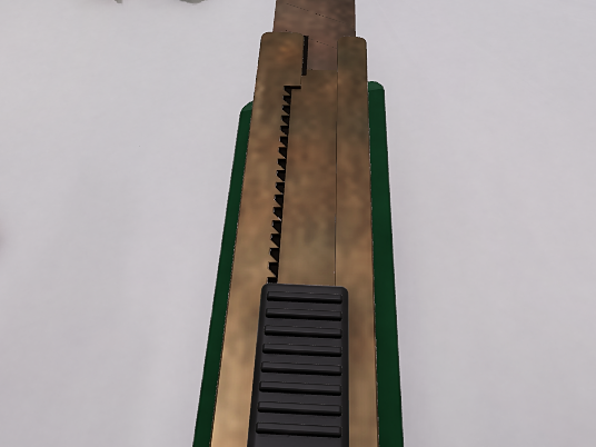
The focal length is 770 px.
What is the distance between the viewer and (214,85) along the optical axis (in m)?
0.228

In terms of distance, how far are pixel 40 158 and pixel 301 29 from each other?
0.089 meters

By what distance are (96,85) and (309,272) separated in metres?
0.136

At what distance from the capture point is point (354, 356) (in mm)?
109

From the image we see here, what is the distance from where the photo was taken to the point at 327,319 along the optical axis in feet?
0.357

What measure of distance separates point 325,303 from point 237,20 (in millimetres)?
159

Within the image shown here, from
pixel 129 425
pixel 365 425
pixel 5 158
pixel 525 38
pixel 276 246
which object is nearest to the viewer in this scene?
pixel 365 425

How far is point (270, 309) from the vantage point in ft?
0.357

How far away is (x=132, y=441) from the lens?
158 mm

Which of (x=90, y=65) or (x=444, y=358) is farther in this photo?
(x=90, y=65)

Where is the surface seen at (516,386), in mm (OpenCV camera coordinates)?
(46, 34, 162)

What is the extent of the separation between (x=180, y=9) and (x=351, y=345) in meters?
0.174

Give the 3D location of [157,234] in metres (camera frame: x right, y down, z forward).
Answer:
(-0.036, 0.003, 0.193)

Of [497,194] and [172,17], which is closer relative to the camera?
[497,194]

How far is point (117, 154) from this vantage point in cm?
21.2

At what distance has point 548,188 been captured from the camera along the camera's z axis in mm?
196

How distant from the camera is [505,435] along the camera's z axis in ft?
0.510
